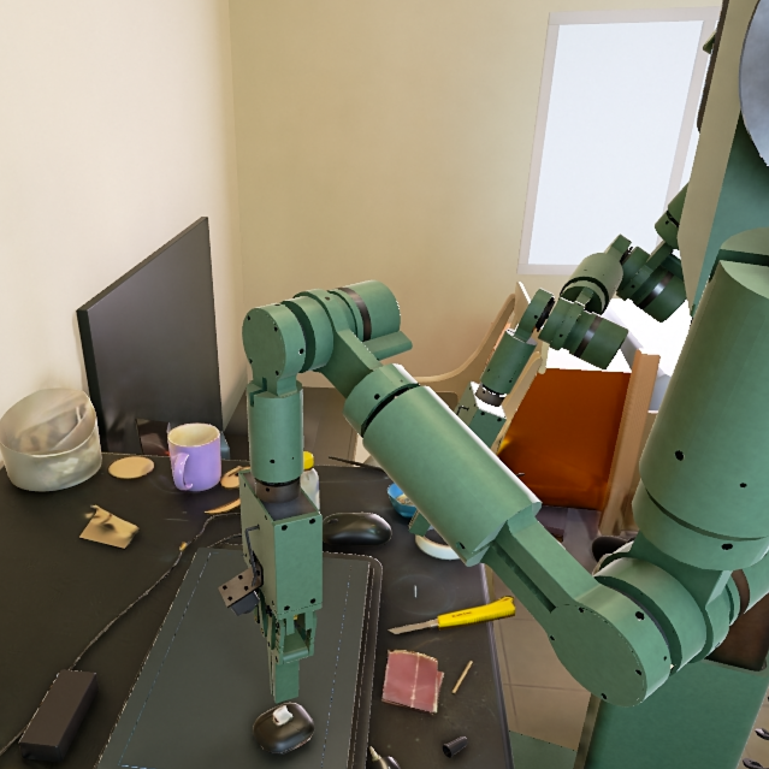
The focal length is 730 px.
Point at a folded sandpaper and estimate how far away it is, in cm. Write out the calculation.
Pixel: (413, 670)
Endpoints: (406, 706), (418, 652)
Size in pixels = √((418 − 406)² + (706 − 652)²) = 55 px
Real size ≈ 6.5 cm
Depth = focal length × real size / size in pixels = 730 × 6.5 / 55 = 86.3 cm
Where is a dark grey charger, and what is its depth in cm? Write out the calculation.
Pixel: (43, 741)
Endpoints: (36, 759), (80, 671)
Size in pixels = √((80 − 36)² + (759 − 671)²) = 98 px
Real size ≈ 10.6 cm
Depth = focal length × real size / size in pixels = 730 × 10.6 / 98 = 79.0 cm
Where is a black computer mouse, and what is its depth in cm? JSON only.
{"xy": [343, 527], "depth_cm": 108.7}
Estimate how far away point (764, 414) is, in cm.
30.5
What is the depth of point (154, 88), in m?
2.088
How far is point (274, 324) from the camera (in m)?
0.512
